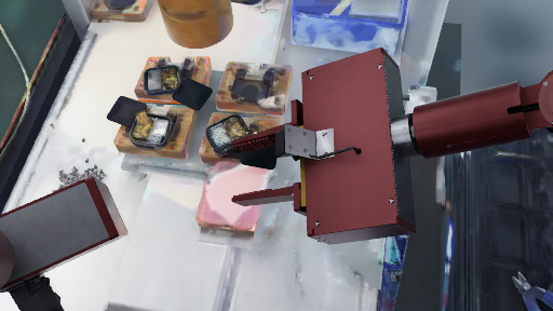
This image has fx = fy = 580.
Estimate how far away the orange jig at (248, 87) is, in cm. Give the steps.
Real size ≈ 8.8 cm
Opposite edges: (219, 85), (290, 90)
Size in pixels = √((290 − 219)² + (90 − 85)²) = 71 px
Distance from the camera = focal length × real size / size in pixels = 580 × 8.8 / 71 = 71.9 cm
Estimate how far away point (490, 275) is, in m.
0.702
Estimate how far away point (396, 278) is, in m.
0.644
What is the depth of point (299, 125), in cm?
54.8
